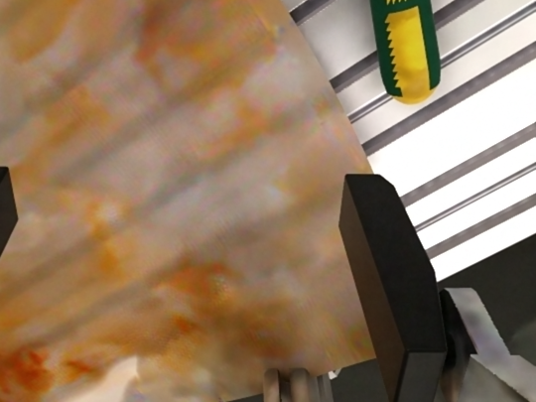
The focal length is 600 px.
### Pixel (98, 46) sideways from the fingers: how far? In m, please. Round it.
Probably 0.05 m left.

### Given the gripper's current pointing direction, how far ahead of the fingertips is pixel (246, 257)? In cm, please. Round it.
13 cm or so.

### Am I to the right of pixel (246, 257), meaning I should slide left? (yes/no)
no

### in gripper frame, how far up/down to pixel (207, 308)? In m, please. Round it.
Shift 0.16 m down.

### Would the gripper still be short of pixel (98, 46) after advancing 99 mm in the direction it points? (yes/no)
yes

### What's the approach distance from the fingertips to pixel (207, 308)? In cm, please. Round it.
Roughly 14 cm.

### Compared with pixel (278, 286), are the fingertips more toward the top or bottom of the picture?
The fingertips are closer to the top edge than pixel (278, 286).

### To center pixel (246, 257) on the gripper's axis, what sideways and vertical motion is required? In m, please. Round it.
Shift 0.02 m right and 0.12 m down.

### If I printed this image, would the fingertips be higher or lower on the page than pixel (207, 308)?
The fingertips are higher in the image.

